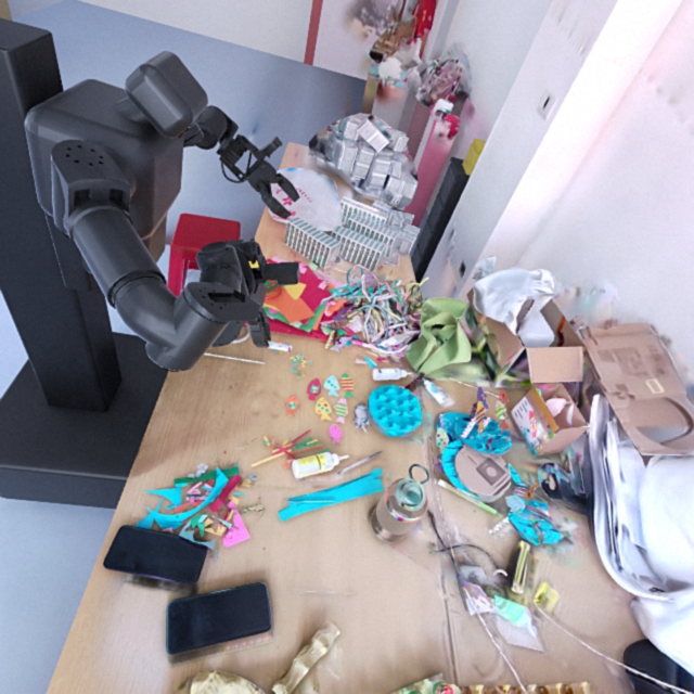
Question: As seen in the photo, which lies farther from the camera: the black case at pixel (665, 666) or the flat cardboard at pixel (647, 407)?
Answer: The flat cardboard.

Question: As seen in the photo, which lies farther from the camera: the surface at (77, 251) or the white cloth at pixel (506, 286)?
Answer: The white cloth at pixel (506, 286).

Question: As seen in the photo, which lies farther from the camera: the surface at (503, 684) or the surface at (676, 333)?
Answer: The surface at (676, 333).

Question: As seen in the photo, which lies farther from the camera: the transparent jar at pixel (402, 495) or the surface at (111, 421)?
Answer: The surface at (111, 421).

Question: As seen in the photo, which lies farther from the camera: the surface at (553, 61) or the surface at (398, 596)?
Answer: The surface at (553, 61).

